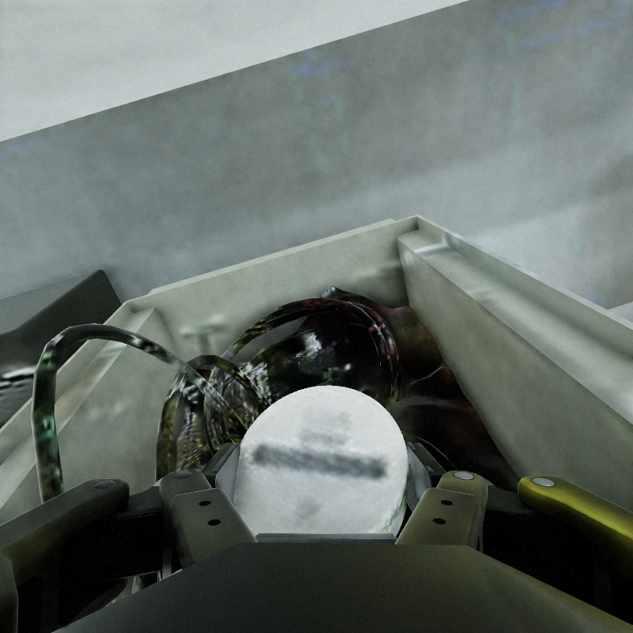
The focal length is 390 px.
How much is the distance from the surface at (x=391, y=142) to the surface at (x=257, y=358)?
A. 21 centimetres
B. 14 centimetres
C. 9 centimetres
Answer: A
What's the 3D distance the surface at (x=135, y=571) to the surface at (x=246, y=311)?
A. 19 centimetres
B. 10 centimetres
C. 37 centimetres
Answer: A
Give me the range from the camera to the surface at (x=135, y=571).
A. 10 centimetres
B. 2 centimetres
C. 4 centimetres
Answer: A
